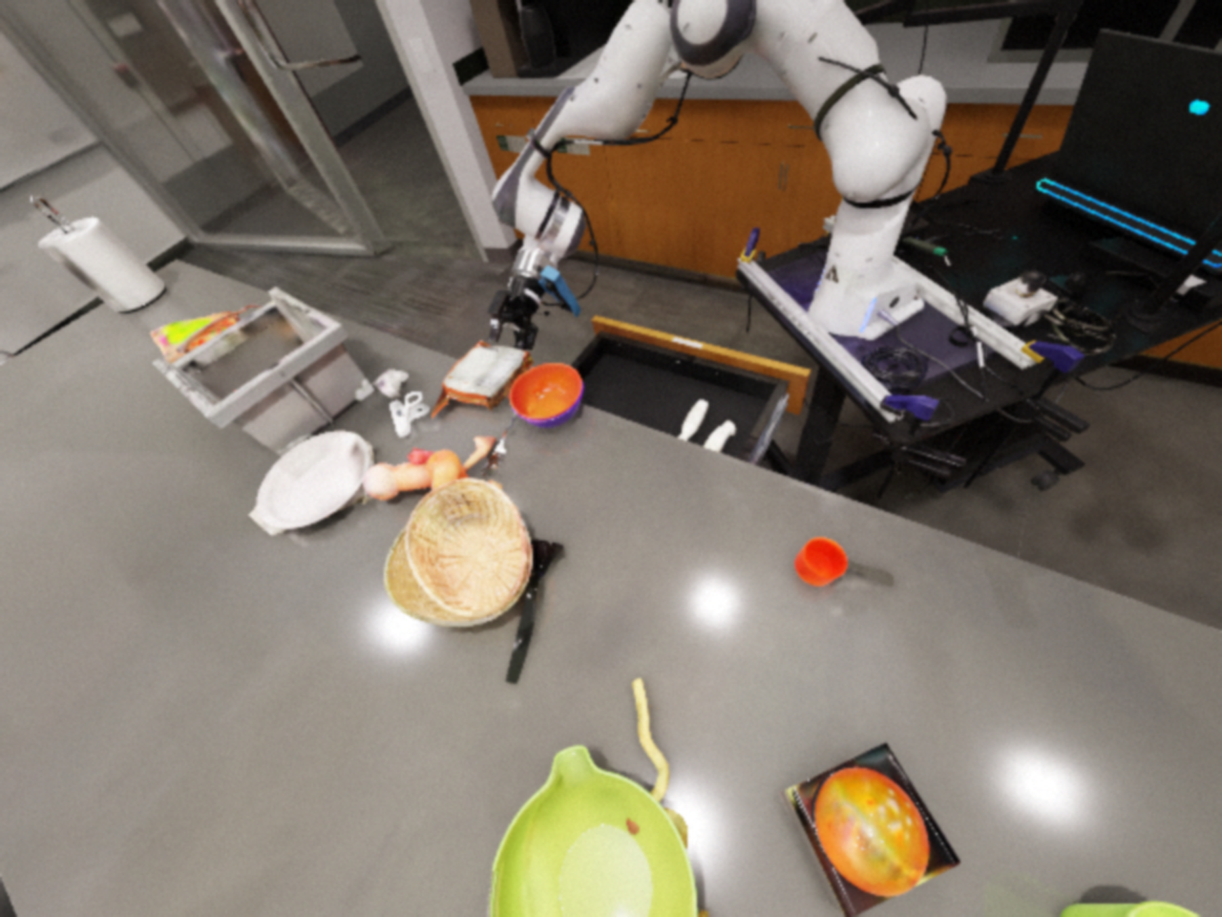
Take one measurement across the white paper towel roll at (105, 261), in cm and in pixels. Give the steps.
Real size ≈ 15.9 cm
Edges: (84, 284), (123, 242)
Size in the image = sqrt((123 - 84)^2 + (284 - 242)^2) = 57 px
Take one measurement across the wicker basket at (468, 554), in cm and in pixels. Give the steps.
Real size ≈ 16.5 cm
Edges: (414, 575), (520, 522)
Size in the image = sqrt((520 - 414)^2 + (575 - 522)^2) = 119 px
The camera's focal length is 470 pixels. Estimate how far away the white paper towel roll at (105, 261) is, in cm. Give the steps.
Distance = focal length * real size / size in the image = 470 * 15.9 / 57 = 131.1 cm
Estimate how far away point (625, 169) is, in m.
2.226
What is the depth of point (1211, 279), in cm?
87.6
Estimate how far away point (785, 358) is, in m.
2.144
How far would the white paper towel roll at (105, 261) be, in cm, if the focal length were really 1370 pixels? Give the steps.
Distance = focal length * real size / size in the image = 1370 * 15.9 / 57 = 382.2 cm
